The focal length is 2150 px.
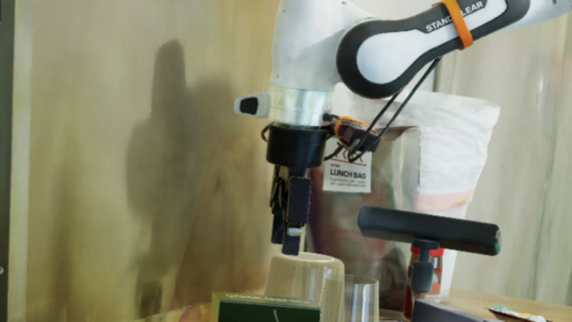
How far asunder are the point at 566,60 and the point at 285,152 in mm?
1390

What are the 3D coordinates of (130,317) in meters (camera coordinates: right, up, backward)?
(-0.203, -0.204, -2.811)

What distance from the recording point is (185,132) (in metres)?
2.927

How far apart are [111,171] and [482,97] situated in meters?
1.513

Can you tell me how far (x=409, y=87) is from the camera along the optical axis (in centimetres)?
402.4

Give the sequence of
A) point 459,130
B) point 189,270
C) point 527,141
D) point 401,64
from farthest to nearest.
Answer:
point 527,141
point 459,130
point 189,270
point 401,64

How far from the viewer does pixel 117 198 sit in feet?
9.045

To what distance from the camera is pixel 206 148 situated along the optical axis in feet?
9.818

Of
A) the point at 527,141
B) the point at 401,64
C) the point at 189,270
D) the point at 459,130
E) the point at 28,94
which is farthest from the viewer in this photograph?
the point at 527,141

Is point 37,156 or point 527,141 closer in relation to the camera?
point 37,156

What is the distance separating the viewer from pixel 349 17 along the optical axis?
9.164 feet

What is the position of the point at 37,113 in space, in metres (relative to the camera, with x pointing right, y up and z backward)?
(-0.295, 0.057, -2.558)

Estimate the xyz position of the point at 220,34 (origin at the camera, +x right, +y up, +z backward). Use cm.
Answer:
(-9.2, 17.7, -301.0)

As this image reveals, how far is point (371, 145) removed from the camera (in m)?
2.697

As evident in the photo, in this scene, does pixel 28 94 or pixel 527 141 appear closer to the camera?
pixel 28 94

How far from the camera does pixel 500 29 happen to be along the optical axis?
8.966 feet

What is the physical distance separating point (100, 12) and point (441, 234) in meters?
0.513

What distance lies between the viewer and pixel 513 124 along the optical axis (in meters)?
4.098

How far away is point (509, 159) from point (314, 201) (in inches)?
34.09

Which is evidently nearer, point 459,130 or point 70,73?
point 70,73

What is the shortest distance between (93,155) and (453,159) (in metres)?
0.877

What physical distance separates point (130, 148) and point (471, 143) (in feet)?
2.651

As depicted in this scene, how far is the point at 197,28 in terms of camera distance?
2943 mm
